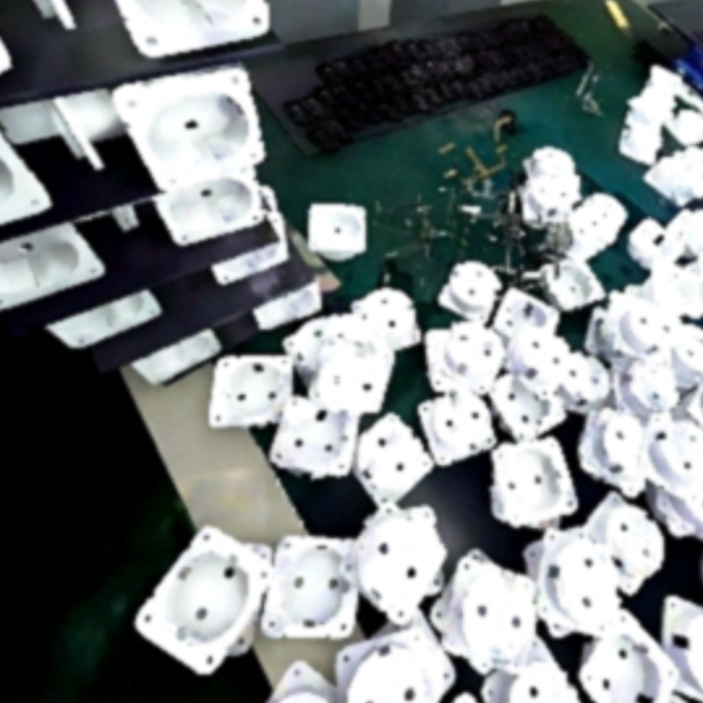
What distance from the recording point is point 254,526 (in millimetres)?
300

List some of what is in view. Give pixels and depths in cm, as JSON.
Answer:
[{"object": "white socket block", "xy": [385, 479], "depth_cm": 28.9}]

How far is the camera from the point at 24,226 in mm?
189

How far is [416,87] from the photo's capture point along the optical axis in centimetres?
44.8

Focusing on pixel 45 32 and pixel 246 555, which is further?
pixel 246 555

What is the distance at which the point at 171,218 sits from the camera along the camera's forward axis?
0.223 meters

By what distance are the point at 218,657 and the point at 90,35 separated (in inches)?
10.33

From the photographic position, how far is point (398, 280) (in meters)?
0.362

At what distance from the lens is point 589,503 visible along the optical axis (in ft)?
0.977

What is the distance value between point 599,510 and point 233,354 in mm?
279

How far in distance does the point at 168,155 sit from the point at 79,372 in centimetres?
19.5

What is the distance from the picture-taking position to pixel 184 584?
27.2 centimetres

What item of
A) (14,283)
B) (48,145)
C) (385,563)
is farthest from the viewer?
(385,563)

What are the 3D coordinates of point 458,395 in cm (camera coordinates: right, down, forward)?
(8.3, 2.6, 30.7)

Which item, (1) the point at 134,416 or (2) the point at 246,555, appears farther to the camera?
(1) the point at 134,416

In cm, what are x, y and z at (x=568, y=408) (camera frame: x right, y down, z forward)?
(17.4, 4.0, 31.9)

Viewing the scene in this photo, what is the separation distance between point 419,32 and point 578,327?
436mm

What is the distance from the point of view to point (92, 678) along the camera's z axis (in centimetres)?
27.9
